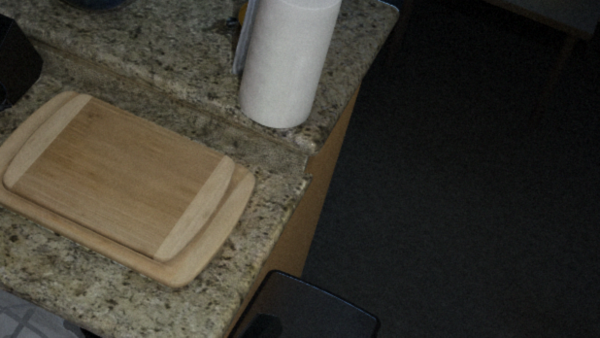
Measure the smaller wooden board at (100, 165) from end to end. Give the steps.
True size ≈ 36.8 cm
Edges: (32, 133), (210, 217)
Apparent size = √((210 − 32)² + (217 − 133)²) = 197 px
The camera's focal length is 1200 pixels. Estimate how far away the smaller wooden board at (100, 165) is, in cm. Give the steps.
Distance from the camera = focal length × true size ÷ apparent size = 1200 × 36.8 ÷ 197 = 224.2 cm
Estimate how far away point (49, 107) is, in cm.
228.1
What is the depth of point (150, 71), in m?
2.257
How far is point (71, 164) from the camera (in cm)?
215.8
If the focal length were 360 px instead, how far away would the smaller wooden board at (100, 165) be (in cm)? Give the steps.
Distance from the camera = focal length × true size ÷ apparent size = 360 × 36.8 ÷ 197 = 67.2 cm
